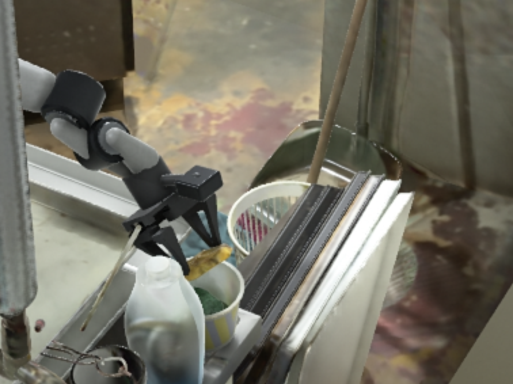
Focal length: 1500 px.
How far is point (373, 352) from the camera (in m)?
2.987
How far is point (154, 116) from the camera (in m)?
3.504
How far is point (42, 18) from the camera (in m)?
3.233
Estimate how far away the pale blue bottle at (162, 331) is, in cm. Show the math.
Actual span ~ 9.6 cm
Endpoints: (124, 331), (204, 331)
Span in the image = 204 - 124 = 80 px
Depth = focal length * actual span / span in the image = 1500 * 9.6 / 80 = 180.0 cm
